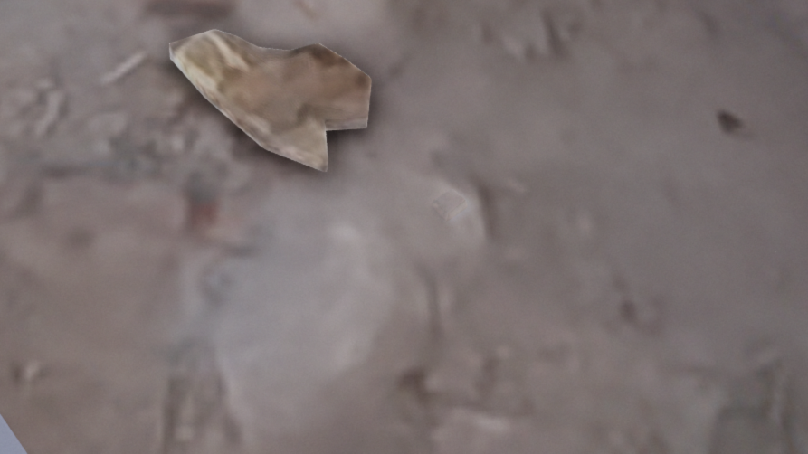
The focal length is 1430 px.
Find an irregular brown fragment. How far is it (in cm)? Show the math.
Location: (267, 83)
Endpoints: (206, 31), (340, 130)
Span in the image = √((340 − 206)² + (130 − 31)²) = 167 px
Physical span ≈ 4.9 cm
Distance from the camera = focal length × physical span ÷ span in the image = 1430 × 4.9 ÷ 167 = 42.0 cm
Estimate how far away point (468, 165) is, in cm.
39.9
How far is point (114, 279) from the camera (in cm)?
37.2
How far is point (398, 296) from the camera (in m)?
0.373
